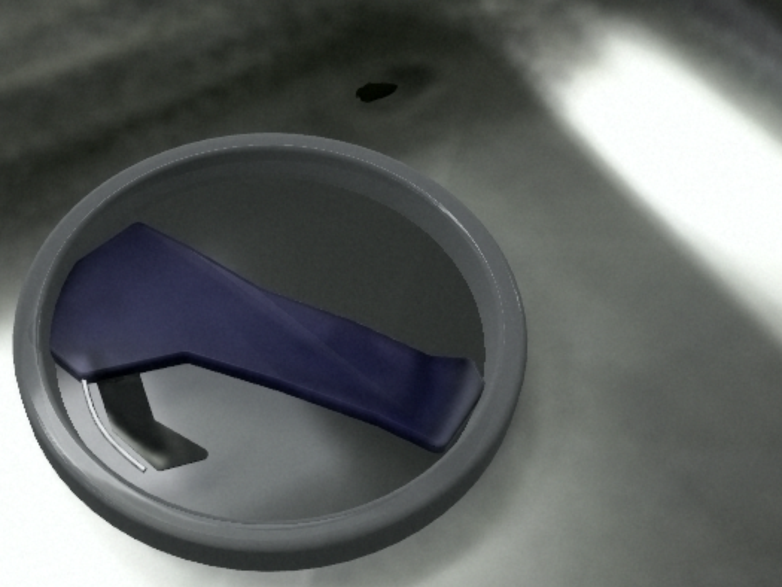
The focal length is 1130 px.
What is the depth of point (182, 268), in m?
0.209
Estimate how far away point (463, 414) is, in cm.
19.2
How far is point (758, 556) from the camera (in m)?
0.184
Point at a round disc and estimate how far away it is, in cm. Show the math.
Pixel: (256, 383)
Opposite edges: (11, 352), (526, 352)
Apparent size = 526 − 11 = 515 px
True size ≈ 8.8 cm
Distance = focal length × true size / apparent size = 1130 × 8.8 / 515 = 19.3 cm
